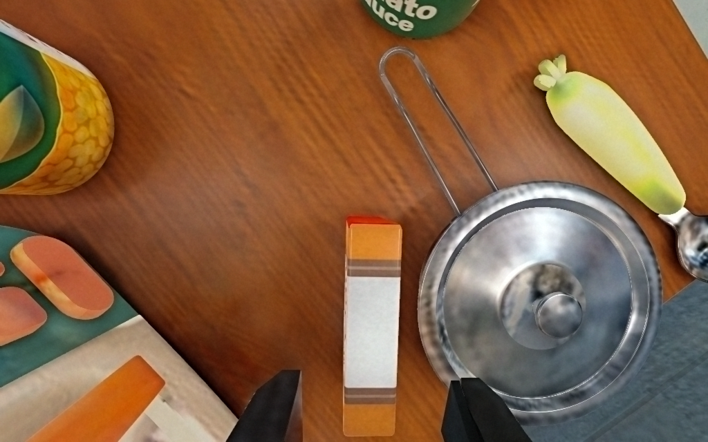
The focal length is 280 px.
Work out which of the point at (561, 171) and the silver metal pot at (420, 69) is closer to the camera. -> silver metal pot at (420, 69)
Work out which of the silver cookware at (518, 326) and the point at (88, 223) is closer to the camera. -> silver cookware at (518, 326)
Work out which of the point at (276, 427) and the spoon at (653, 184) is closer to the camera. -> point at (276, 427)
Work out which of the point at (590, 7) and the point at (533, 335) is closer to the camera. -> point at (533, 335)
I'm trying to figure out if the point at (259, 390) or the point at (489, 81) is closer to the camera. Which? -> point at (259, 390)
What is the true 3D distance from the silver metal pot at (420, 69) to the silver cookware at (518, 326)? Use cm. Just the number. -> 10.9
